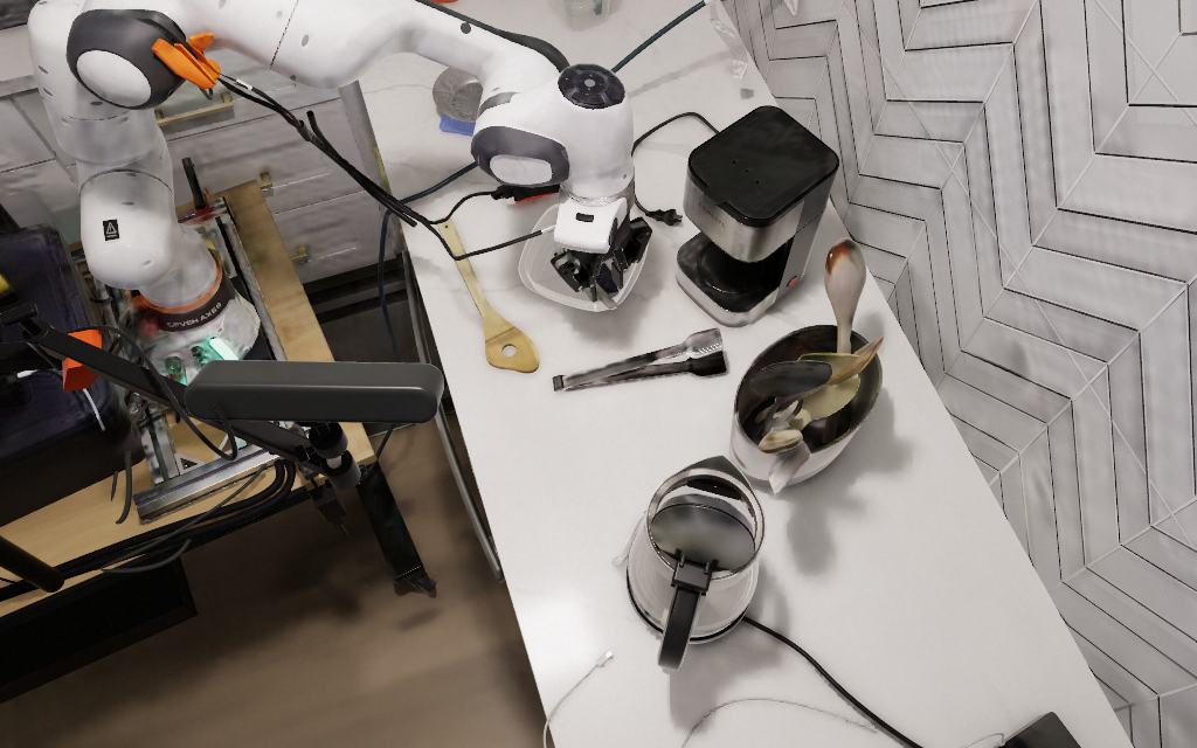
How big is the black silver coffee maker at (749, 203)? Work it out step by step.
Physical size ≈ 30.3 cm
Opposite edges: (711, 319), (781, 108)
Apparent size = √((781 − 711)² + (319 − 108)²) = 222 px
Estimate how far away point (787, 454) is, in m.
1.099
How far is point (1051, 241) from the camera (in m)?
0.993
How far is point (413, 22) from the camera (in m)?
1.030
